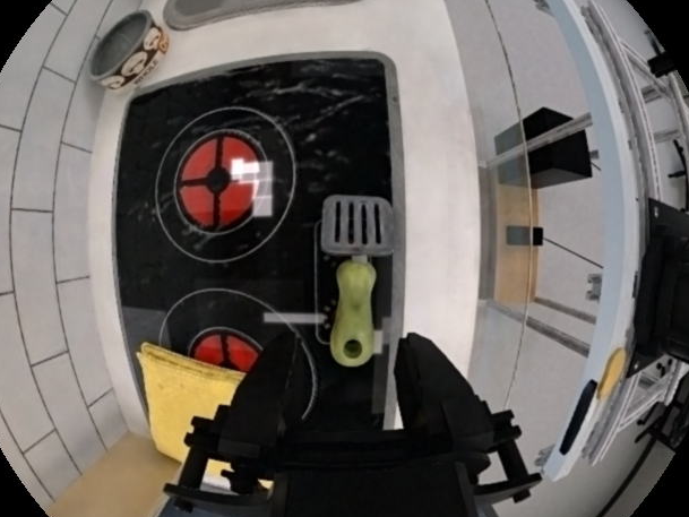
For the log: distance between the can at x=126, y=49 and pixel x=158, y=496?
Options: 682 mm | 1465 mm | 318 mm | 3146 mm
318 mm
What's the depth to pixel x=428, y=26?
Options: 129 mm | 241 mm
129 mm
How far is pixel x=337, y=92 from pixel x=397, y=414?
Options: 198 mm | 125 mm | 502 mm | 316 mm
198 mm
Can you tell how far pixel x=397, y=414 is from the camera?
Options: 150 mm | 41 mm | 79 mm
150 mm
